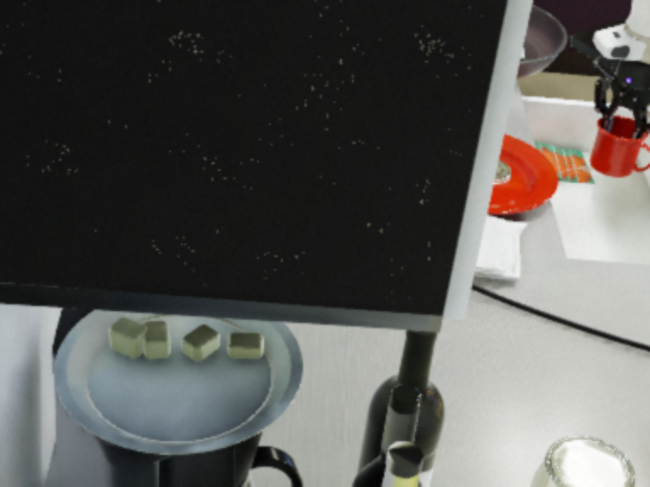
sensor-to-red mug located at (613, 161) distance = 2.194 metres
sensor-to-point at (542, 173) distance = 2.024 metres
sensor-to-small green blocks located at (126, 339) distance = 1.074 metres
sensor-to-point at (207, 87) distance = 0.780 metres
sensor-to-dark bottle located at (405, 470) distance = 1.065 metres
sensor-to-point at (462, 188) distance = 0.827 metres
